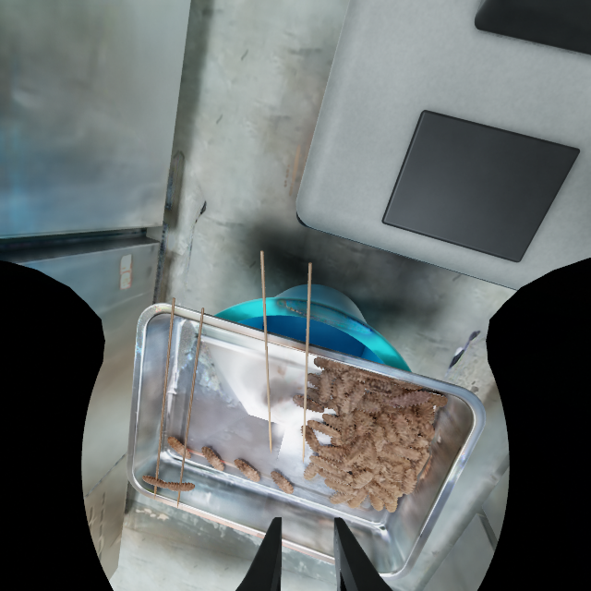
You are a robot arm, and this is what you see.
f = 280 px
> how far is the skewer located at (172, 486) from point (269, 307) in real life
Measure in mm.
Roughly 276 millimeters.
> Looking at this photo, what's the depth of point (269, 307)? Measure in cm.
Maybe 34.6 centimeters.
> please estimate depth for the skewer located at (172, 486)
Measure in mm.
Around 375 millimeters.
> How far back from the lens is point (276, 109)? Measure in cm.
The camera is 57.8 centimeters from point (276, 109).
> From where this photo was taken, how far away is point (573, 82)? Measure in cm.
33.4 centimeters or so.
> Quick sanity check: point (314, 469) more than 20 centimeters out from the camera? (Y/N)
Y.
